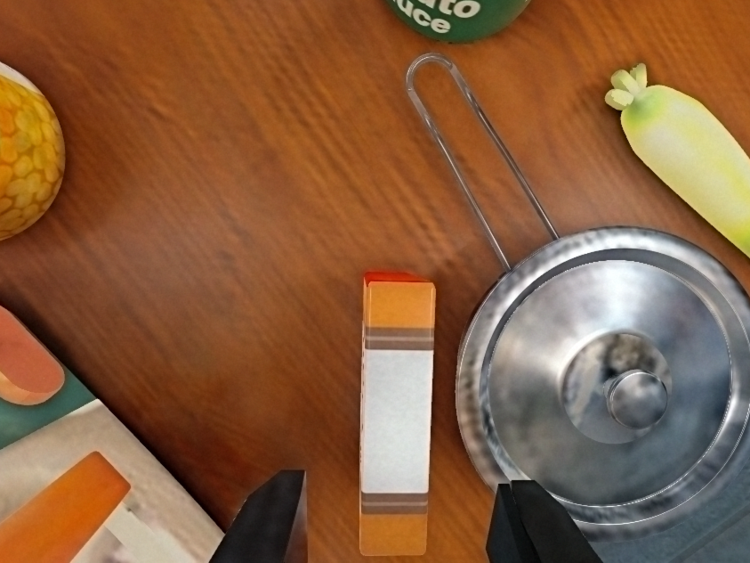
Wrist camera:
Only counting the approach direction, the surface at x=388, y=103 is forward of the fingertip plane by 0.086 m.
To line the gripper up with the silver cookware, it needs to move 0.060 m right.
Measured at the fingertips, my distance to the surface at x=84, y=348 is 0.126 m.
I can touch the silver metal pot @ x=459, y=82 with my fingertips by moving 0.020 m right, 0.101 m up and 0.060 m forward.
